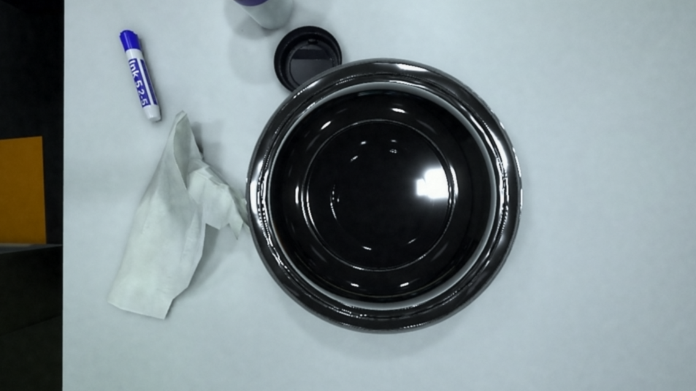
what depth is the clear domed bowl lid at (376,209) at Answer: 280 mm
Checking: how far is the blue marker at (150,106) from my camera right now? Answer: 428 mm
Tell me the distance from the camera to point (121,106). Answer: 452 mm
How far back from the lens is the crumpled white paper at (151,256)? Answer: 424 mm
What's the 3D distance the blue marker at (150,106) to point (577,130)? Answer: 513 mm
